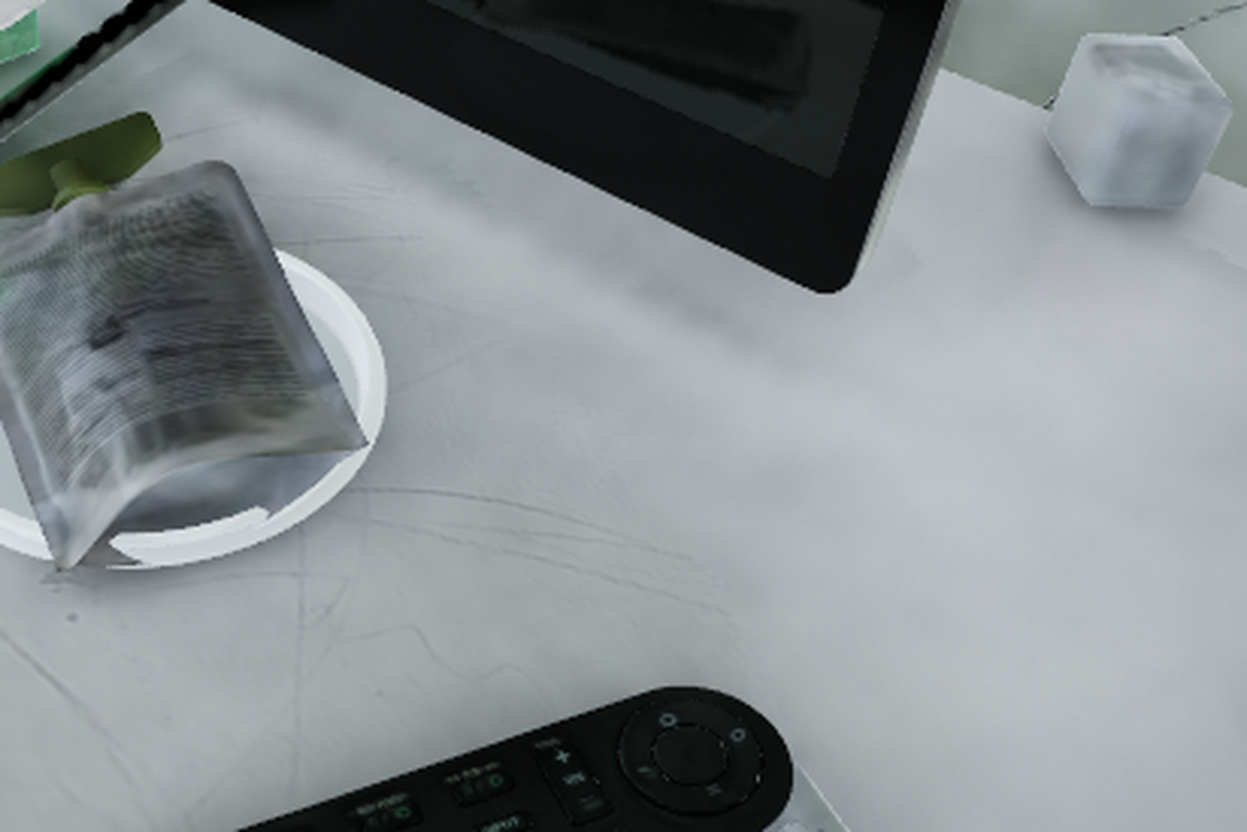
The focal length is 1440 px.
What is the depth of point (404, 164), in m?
0.45
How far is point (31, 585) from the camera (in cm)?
32.1
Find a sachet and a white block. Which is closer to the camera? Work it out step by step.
Sachet: pixel (174, 382), depth ~ 31.8 cm
White block: pixel (1151, 98), depth ~ 43.2 cm
Comparison: 31.8 < 43.2
Closer: sachet
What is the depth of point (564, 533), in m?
0.34
